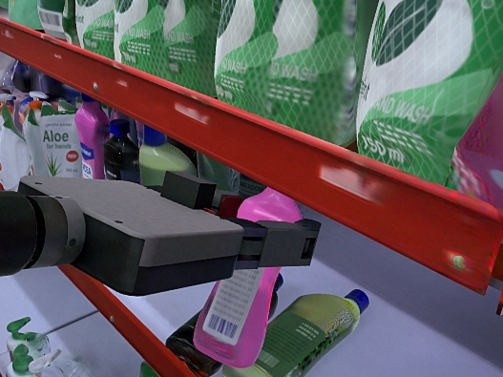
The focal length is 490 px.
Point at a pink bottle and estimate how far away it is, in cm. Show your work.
Position in the image: (220, 327)
Endpoints: (204, 305), (267, 319)
Apparent size = sqrt((267 - 204)**2 + (319 - 305)**2) = 65 px
True size ~ 7.2 cm
Distance = focal length * true size / apparent size = 490 * 7.2 / 65 = 54.3 cm
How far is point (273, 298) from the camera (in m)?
0.647
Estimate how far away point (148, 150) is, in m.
0.696
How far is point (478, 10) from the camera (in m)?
0.241
